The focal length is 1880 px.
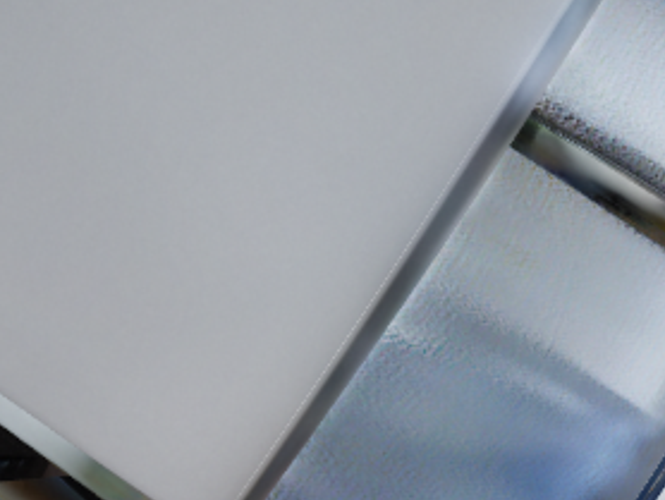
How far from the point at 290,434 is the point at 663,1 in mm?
482

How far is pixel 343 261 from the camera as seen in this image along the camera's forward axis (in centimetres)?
153.3

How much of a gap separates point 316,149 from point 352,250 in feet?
0.291

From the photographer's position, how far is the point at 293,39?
1.566 metres

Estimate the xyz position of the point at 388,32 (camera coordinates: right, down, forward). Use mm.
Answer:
(46, -178, 1546)

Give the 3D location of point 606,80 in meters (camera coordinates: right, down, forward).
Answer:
(0.233, -0.145, 1.592)

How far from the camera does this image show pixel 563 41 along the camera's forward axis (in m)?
1.555

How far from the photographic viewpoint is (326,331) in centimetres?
153.0

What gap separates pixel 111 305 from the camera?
157.7 cm

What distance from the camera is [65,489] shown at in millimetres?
1880

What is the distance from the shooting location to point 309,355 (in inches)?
60.28

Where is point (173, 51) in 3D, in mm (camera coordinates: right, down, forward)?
(-131, -165, 1590)

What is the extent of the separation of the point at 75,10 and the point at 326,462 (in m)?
0.437

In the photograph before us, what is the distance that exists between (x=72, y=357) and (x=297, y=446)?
0.656 ft

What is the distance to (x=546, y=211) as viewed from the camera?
5.218ft

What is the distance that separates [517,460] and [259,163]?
1.078 ft

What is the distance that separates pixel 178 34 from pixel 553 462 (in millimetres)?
476

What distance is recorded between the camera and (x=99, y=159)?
5.234 feet
